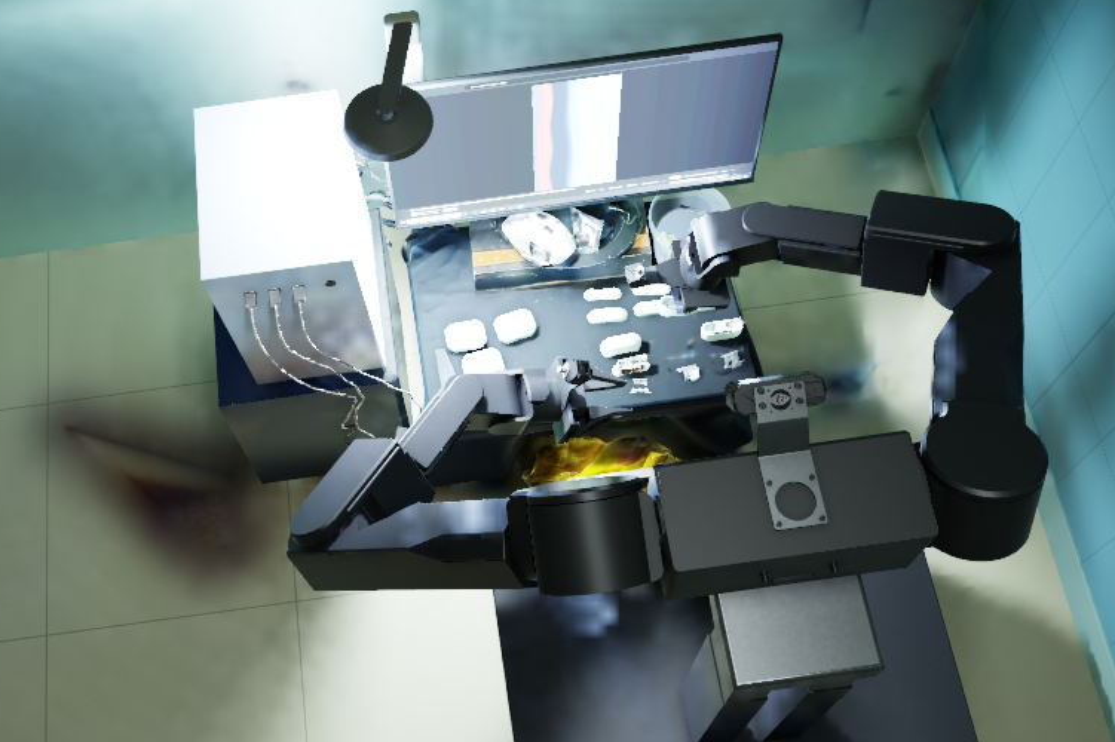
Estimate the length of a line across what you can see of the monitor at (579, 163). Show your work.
True size ~ 52.3 cm
Edge pixels: (389, 189), (761, 139)
Size in the image = sqrt((761 - 389)**2 + (189 - 139)**2) = 375 px
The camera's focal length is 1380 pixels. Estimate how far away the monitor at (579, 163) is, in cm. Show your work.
Distance = focal length * true size / size in the image = 1380 * 52.3 / 375 = 192.5 cm
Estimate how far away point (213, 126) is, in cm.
175.2
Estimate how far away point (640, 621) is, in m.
1.911
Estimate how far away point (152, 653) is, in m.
2.171
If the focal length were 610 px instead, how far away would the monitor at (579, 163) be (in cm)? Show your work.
Distance = focal length * true size / size in the image = 610 * 52.3 / 375 = 85.1 cm
